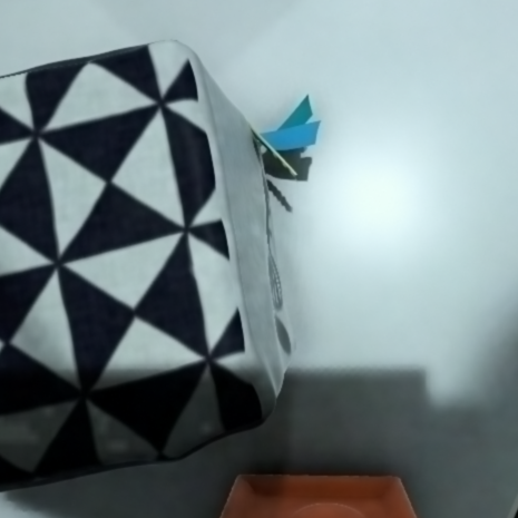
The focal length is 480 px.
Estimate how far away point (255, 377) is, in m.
0.093
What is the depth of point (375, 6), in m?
0.181
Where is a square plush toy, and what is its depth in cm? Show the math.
Pixel: (85, 322)
Opposite edges: (106, 52), (106, 472)
Size in the image = 472 − 52 = 420 px
Physical size ≈ 8.0 cm
Depth = focal length × physical size / size in the image = 480 × 8.0 / 420 = 9.1 cm
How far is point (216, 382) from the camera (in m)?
0.090
